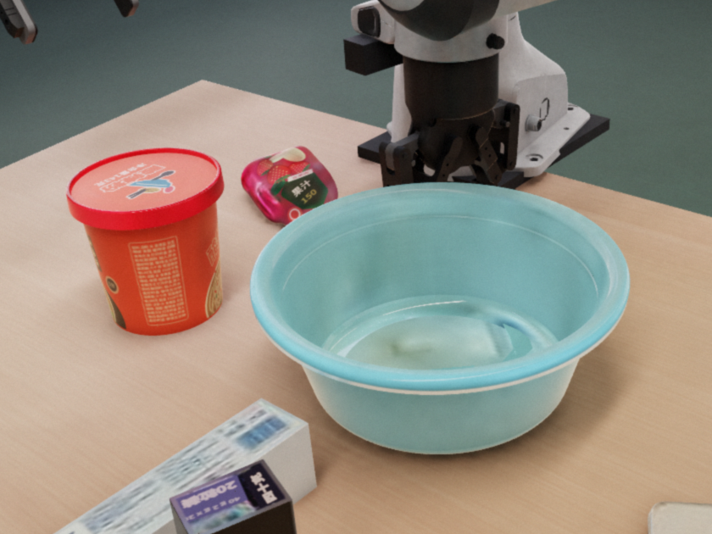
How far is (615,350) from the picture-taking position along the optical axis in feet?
2.259

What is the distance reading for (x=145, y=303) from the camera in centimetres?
72.8

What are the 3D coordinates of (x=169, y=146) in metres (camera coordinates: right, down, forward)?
(-0.200, -0.129, 1.055)

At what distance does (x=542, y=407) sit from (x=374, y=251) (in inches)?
7.51

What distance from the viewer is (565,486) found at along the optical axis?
578 mm

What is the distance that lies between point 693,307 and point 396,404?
0.930ft

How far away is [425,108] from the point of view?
0.754 metres

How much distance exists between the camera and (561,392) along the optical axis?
616 millimetres

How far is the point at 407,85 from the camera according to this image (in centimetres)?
76.3

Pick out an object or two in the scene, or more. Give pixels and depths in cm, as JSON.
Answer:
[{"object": "light blue basin", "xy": [510, 314], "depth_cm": 72.5}]

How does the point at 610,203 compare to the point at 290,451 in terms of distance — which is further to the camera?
the point at 610,203

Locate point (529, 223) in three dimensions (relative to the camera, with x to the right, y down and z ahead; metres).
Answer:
(0.125, -0.031, 0.701)

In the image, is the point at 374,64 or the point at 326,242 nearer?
the point at 326,242

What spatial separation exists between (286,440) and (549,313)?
23.3cm

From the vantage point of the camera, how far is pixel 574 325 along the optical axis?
66.1 cm

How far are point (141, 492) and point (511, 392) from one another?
0.213 meters

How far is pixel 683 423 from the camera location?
618 millimetres

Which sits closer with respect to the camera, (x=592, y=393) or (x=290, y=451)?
(x=290, y=451)
